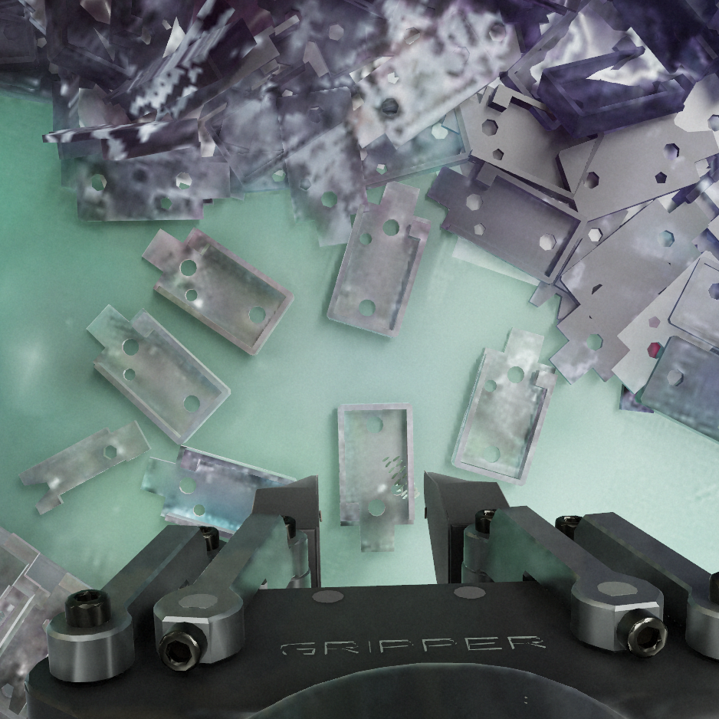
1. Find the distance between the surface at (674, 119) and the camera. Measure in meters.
Its depth is about 0.251m.
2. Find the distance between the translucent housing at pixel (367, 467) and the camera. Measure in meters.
Its depth is about 0.252m.
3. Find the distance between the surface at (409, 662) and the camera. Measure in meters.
Its depth is about 0.118m.
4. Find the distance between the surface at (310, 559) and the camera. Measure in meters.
Its depth is about 0.174m.
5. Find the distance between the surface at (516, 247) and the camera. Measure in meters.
Its depth is about 0.254m.
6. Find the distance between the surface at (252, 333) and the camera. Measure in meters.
Its depth is about 0.252m.
